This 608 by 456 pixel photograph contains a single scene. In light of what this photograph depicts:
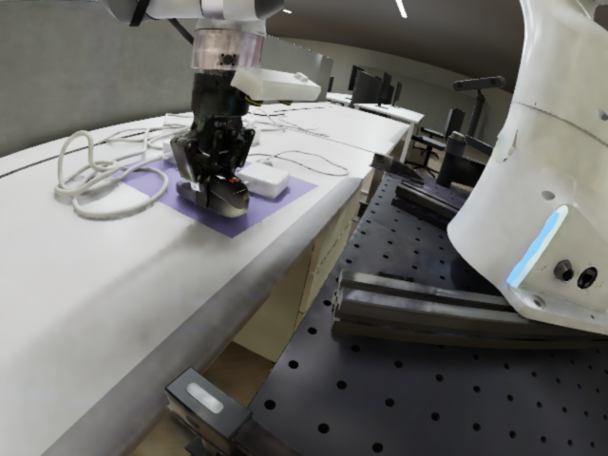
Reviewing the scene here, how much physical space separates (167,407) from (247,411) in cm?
4.5

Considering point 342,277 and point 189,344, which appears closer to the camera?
point 342,277

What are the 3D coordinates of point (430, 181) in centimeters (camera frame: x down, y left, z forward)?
(-8.9, -24.6, 53.5)

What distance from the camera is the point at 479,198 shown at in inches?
9.08

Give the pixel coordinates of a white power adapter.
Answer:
[260, 180]

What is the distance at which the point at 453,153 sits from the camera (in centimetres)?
49.1

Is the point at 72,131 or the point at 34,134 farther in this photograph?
the point at 72,131

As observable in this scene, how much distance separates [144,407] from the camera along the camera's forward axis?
161 mm

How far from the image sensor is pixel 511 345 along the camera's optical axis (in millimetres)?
182

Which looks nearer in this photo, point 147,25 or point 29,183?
point 29,183

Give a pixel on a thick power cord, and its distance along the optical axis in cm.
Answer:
(155, 138), 66.3 cm

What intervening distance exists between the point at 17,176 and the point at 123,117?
48.5cm

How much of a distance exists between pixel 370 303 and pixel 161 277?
211mm

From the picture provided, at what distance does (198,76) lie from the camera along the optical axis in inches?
11.73

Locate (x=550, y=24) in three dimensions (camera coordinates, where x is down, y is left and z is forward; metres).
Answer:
(-0.156, -0.188, 0.132)

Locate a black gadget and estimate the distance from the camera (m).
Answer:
(233, 201), 0.367 m

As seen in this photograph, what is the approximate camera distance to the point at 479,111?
2.323 ft

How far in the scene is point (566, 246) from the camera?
0.542ft

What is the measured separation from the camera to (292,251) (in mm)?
368

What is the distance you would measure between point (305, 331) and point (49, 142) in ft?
2.816
